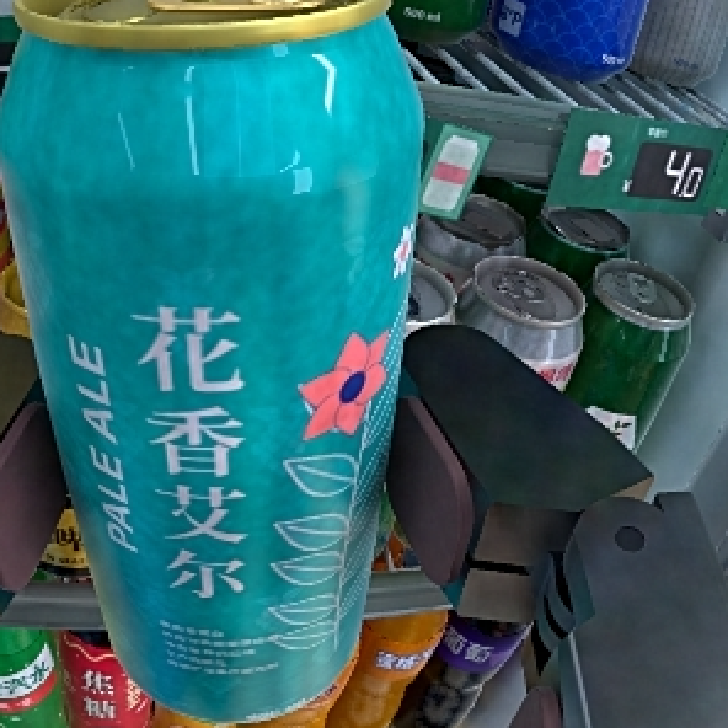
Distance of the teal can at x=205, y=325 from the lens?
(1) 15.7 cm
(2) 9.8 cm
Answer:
(2) 9.8 cm
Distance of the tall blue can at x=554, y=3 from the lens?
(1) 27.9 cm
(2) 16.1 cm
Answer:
(1) 27.9 cm
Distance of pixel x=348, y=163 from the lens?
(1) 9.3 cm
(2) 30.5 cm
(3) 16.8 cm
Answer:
(1) 9.3 cm
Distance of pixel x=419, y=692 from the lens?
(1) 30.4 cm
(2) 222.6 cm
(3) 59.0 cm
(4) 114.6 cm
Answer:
(3) 59.0 cm
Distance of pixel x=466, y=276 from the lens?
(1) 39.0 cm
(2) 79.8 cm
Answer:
(1) 39.0 cm
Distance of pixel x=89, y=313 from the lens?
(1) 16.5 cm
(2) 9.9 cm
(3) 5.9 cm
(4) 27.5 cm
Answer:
(2) 9.9 cm
